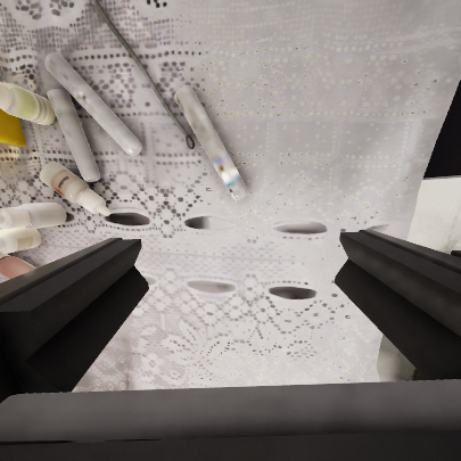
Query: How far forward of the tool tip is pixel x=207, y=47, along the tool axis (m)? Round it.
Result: 0.14
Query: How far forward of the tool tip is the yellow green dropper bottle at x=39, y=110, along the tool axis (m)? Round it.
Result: 0.14
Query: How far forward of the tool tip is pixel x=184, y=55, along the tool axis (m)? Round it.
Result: 0.14
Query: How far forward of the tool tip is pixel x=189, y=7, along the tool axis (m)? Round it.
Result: 0.14
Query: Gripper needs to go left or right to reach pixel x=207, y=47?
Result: left
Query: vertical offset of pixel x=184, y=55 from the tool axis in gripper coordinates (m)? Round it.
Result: up 0.13
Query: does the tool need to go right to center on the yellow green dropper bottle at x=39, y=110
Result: No.
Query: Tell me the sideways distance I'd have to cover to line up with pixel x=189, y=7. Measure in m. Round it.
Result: left 0.04
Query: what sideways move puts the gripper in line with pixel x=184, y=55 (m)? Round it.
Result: left 0.04
